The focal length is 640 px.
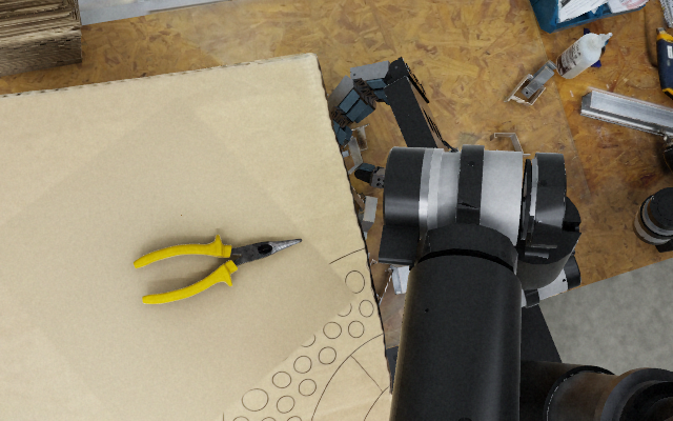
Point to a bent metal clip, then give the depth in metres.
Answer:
(358, 158), 0.947 metres

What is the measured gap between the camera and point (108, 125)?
2.381 ft

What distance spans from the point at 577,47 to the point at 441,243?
0.801m

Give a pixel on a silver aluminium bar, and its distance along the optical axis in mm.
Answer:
[627,108], 1162 mm

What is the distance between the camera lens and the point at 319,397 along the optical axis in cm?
71.0

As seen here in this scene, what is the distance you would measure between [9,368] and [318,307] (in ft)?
1.083

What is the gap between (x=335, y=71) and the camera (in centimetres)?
109.2

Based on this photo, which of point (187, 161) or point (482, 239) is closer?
point (482, 239)

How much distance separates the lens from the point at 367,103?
90.3 cm

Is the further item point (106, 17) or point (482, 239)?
point (106, 17)

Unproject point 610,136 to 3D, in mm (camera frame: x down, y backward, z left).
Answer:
(-137, -1183, -506)

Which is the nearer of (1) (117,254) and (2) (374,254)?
(1) (117,254)

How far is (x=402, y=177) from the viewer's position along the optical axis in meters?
0.490

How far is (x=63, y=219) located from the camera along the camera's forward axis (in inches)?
27.31

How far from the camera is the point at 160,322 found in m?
0.685

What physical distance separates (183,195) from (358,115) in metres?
0.300

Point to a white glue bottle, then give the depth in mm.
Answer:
(565, 61), 1151 mm

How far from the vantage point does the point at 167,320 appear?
686 mm

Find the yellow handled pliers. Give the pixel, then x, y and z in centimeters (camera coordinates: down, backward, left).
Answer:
(248, 253), at (4.6, -69.4, 9.5)

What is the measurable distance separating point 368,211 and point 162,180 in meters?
0.392

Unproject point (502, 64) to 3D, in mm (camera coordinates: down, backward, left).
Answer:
(-264, -1162, -301)
